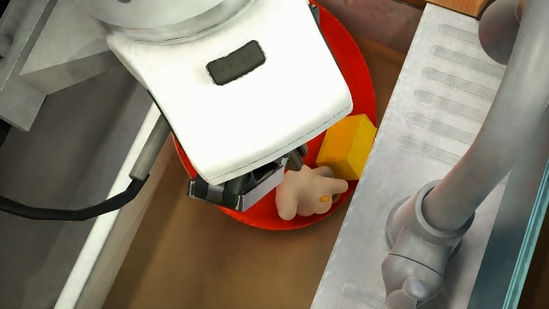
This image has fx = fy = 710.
How far from the camera would you say the toy at x=309, y=197 is? (in cm) Spell it out.

Fifty-three centimetres

What distance is the tap lever at x=419, y=288 from the camera at? (in cm) Spell it out.

Thirty-six centimetres

Please tell me the depth of pixel x=364, y=177 as seen from the camera. (in cm) Spell it out.

Forty-eight centimetres

Which of these is closer to the viewer: pixel x=22, y=303 or pixel x=150, y=31?

Pixel x=150, y=31

